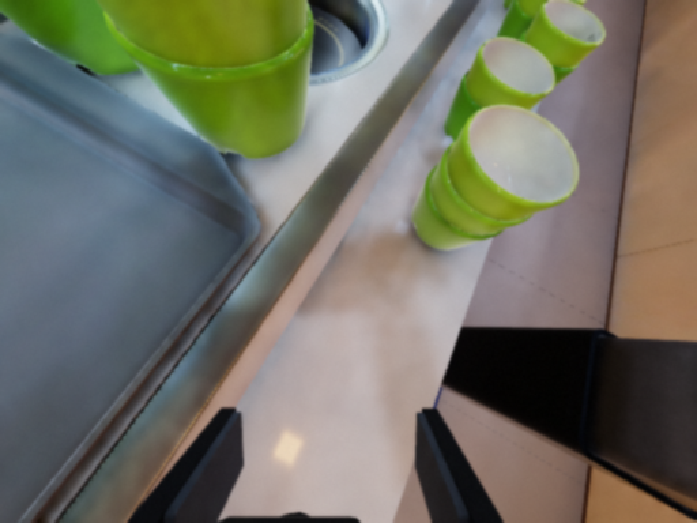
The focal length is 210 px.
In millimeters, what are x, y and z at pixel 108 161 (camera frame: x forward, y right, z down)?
(154, -175, -73)

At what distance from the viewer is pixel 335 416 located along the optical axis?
0.749 ft

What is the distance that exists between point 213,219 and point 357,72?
0.683 ft

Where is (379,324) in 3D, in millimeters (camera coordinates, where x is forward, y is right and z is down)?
(262, 38, 79)

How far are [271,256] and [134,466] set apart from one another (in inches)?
5.13

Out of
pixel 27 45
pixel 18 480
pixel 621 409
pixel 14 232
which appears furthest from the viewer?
pixel 621 409

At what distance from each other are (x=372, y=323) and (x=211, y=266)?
0.186 meters

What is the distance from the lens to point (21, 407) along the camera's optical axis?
4.33 inches

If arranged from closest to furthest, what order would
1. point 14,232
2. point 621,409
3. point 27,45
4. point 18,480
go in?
1. point 18,480
2. point 14,232
3. point 27,45
4. point 621,409

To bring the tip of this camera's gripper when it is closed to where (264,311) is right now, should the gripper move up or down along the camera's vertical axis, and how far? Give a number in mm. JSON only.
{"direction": "up", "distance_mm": 47}

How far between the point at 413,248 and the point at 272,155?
209mm

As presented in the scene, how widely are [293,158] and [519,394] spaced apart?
0.471m

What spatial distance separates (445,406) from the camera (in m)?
0.968

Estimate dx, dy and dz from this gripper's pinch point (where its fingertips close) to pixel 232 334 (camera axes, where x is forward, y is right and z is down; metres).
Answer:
(0.038, -0.065, -0.034)

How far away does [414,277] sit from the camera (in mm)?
286

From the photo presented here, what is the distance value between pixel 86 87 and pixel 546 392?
59.3 centimetres

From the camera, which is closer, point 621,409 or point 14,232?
point 14,232

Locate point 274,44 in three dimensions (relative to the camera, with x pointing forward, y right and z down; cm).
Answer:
(10.8, -3.8, -11.2)

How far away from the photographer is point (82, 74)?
0.505ft

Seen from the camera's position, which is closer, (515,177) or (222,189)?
(222,189)

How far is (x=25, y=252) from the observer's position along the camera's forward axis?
0.427 feet

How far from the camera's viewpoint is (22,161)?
0.478 feet

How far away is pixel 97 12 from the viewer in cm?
14.6

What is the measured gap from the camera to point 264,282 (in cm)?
14.4

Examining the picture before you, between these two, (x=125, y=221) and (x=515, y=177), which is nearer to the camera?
(x=125, y=221)

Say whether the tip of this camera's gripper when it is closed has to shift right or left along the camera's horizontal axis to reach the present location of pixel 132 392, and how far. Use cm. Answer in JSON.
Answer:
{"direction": "left", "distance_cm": 10.0}

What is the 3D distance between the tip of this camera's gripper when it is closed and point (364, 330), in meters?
0.165
